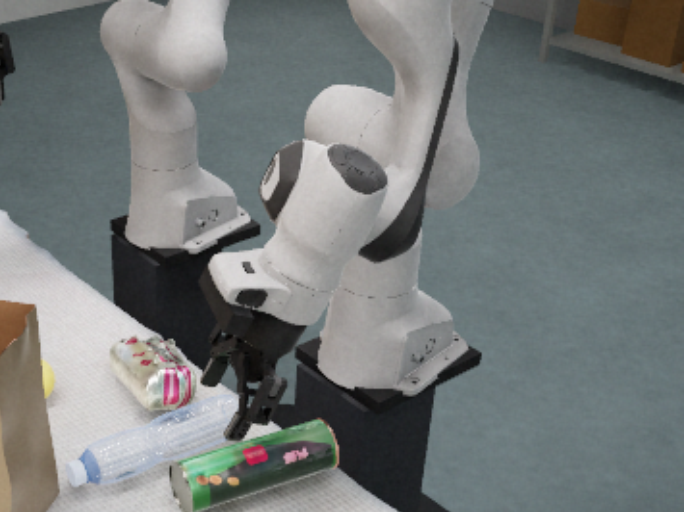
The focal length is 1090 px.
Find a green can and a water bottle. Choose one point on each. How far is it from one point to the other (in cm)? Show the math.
Green can: at (272, 466), depth ≈ 129.6 cm
Water bottle: at (185, 432), depth ≈ 135.2 cm
Difference in the image plane ≈ 10.9 cm
Depth difference = 135.2 - 129.6 = 5.6 cm
Total distance = √(difference in the image plane² + depth difference²) = √(10.9² + 5.6²) = 12.3 cm
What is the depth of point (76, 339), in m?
1.620
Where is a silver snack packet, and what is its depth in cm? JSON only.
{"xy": [133, 357], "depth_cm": 149.0}
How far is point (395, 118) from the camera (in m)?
1.295
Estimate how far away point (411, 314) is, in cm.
146.0
